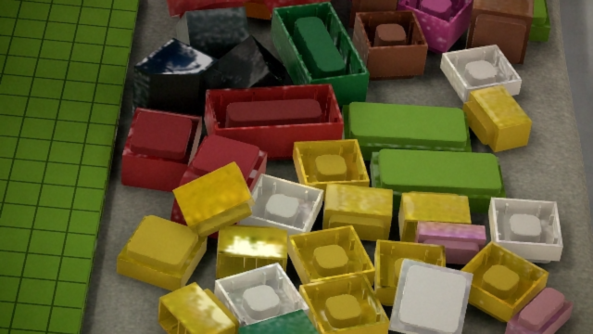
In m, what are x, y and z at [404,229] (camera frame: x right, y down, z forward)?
(0.051, 0.030, 0.878)

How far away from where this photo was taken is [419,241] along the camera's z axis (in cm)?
87.0

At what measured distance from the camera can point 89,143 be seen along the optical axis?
2.975ft

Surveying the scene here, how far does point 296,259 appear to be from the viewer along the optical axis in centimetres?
85.3

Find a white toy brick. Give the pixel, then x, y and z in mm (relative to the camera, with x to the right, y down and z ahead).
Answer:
(241, 293), at (-25, 57, 840)

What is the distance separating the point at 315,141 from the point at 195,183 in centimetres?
8.3

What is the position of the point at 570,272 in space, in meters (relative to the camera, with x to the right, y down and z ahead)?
(0.130, 0.050, 0.880)

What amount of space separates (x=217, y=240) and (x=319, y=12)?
17.1 centimetres

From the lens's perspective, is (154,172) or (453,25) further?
(453,25)

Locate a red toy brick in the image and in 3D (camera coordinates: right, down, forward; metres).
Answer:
(145, 160), at (-0.072, -0.003, 0.886)

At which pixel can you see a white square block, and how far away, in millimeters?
(540, 242), 885 millimeters

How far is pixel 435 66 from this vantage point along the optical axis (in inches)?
39.13

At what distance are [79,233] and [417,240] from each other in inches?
6.22

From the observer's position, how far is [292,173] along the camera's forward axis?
917mm

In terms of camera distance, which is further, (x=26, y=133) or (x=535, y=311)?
(x=26, y=133)

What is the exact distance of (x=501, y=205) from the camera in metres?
0.896

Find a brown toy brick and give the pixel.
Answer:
(385, 55)

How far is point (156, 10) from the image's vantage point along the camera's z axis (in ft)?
3.312

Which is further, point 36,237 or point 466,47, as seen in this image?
point 466,47

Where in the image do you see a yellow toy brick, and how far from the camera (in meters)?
(493, 121), 0.936 meters

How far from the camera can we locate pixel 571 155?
0.947m

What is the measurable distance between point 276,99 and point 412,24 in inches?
3.86
